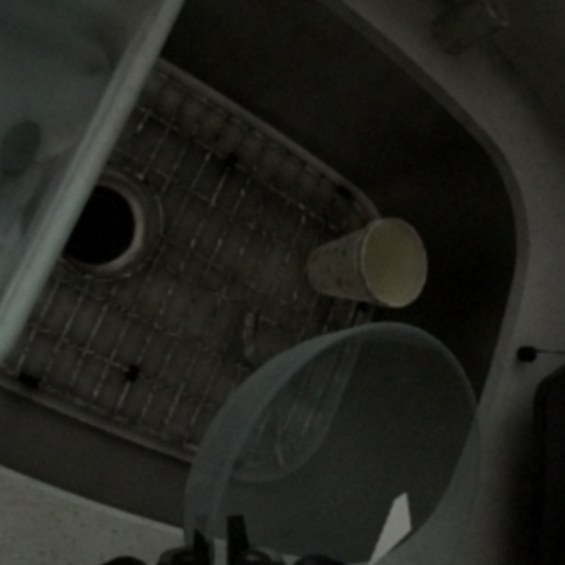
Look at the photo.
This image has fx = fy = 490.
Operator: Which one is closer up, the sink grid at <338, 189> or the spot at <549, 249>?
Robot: the spot at <549, 249>
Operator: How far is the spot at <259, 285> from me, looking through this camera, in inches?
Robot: 22.2 inches
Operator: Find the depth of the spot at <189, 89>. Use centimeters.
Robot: 50.5 centimeters
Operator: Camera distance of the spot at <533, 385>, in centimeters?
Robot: 45.0 centimeters
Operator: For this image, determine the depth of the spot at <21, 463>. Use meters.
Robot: 0.250 meters
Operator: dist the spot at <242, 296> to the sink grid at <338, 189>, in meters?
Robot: 0.182 meters
